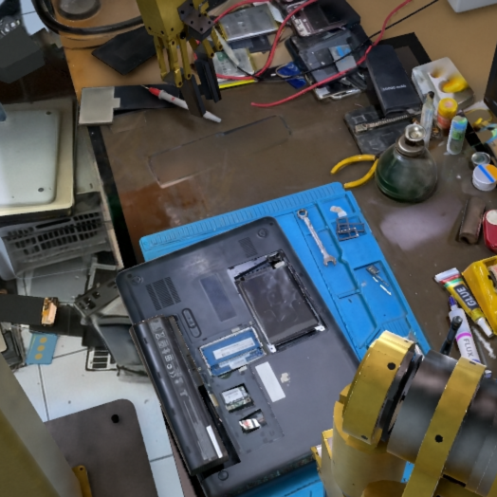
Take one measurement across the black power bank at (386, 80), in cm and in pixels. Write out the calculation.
True span: about 5.2 cm
Endpoints: (373, 85), (406, 73)
Apparent span = sqrt((406 - 373)^2 + (85 - 73)^2) = 35 px
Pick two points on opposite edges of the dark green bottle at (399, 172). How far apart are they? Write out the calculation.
True span: about 8.6 cm
Endpoints: (374, 169), (437, 177)
Apparent span = sqrt((437 - 374)^2 + (177 - 169)^2) = 64 px
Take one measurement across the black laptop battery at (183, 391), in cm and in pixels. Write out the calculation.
True span: about 5.6 cm
Endpoints: (159, 402), (203, 383)
Apparent span = sqrt((203 - 159)^2 + (402 - 383)^2) = 48 px
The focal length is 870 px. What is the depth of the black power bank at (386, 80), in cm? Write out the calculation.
Depth = focal length * true span / apparent span = 870 * 5.2 / 35 = 129.3 cm
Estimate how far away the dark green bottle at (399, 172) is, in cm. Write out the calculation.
Depth = focal length * true span / apparent span = 870 * 8.6 / 64 = 116.9 cm
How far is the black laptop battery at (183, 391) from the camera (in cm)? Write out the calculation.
Depth = focal length * true span / apparent span = 870 * 5.6 / 48 = 101.5 cm
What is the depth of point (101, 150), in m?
1.286
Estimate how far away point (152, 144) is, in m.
1.290
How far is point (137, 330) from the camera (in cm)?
104.8
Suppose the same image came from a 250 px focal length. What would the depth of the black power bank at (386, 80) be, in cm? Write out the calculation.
Depth = focal length * true span / apparent span = 250 * 5.2 / 35 = 37.1 cm
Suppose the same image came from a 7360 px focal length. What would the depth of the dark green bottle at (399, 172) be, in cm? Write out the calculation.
Depth = focal length * true span / apparent span = 7360 * 8.6 / 64 = 989.0 cm
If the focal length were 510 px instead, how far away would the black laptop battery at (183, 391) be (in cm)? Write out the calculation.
Depth = focal length * true span / apparent span = 510 * 5.6 / 48 = 59.5 cm
